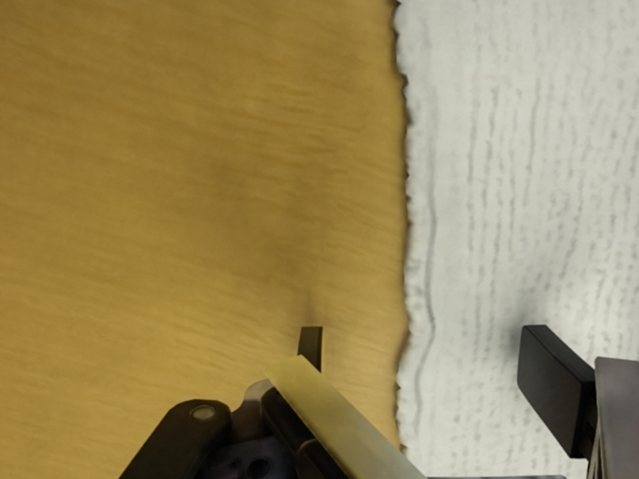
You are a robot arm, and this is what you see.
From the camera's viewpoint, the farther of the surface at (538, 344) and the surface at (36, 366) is the surface at (36, 366).
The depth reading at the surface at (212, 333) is 17.8 cm.
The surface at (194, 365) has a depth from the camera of 18.1 cm.
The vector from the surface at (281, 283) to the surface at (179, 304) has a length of 3.5 cm.
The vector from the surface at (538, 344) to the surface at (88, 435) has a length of 15.6 cm.
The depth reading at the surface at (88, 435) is 18.9 cm.
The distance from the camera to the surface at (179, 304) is 17.6 cm.
